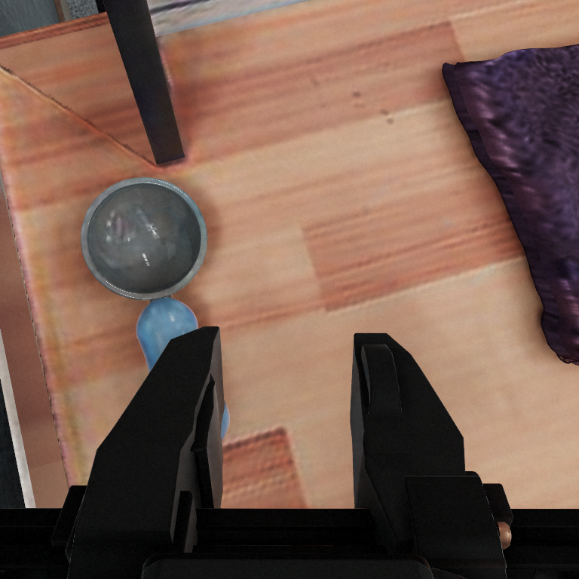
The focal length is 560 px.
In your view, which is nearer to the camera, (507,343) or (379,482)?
(379,482)

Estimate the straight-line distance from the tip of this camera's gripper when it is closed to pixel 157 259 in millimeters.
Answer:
76

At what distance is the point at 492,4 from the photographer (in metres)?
0.208

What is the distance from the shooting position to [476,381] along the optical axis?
182 millimetres

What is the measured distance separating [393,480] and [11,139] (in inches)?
6.73

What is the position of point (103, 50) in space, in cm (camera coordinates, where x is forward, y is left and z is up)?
(19.9, 6.5, 8.4)

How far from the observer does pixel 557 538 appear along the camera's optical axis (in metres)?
0.092

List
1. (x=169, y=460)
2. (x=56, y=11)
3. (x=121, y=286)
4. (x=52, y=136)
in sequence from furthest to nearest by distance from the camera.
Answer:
(x=56, y=11) > (x=52, y=136) > (x=121, y=286) > (x=169, y=460)

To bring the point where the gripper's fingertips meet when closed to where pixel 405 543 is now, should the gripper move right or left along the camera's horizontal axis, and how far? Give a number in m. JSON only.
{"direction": "right", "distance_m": 0.018}

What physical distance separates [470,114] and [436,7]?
0.048 metres

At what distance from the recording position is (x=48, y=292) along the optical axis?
0.182m

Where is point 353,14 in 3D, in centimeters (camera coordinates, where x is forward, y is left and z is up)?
(20.5, -2.3, 10.0)

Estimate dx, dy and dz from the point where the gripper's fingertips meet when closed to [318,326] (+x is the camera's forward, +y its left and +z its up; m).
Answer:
(0.056, -0.010, 0.007)

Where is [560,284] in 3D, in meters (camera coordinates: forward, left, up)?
(0.176, -0.085, 0.002)

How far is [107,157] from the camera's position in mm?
191

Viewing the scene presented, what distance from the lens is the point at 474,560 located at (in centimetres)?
7.9

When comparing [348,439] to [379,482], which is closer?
[379,482]

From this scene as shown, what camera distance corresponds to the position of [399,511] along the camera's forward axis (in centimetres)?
8.5

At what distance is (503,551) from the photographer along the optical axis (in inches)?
3.42

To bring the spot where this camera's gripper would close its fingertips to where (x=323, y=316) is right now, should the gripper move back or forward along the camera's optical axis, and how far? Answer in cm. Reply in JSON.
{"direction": "forward", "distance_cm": 5.7}

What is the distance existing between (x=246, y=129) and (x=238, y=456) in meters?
0.109

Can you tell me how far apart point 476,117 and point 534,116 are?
18 millimetres

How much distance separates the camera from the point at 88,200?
0.618 feet

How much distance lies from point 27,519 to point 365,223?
0.439 ft

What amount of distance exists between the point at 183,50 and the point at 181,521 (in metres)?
0.168

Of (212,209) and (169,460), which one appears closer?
(169,460)

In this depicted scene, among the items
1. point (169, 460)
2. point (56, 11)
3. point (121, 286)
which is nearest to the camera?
point (169, 460)
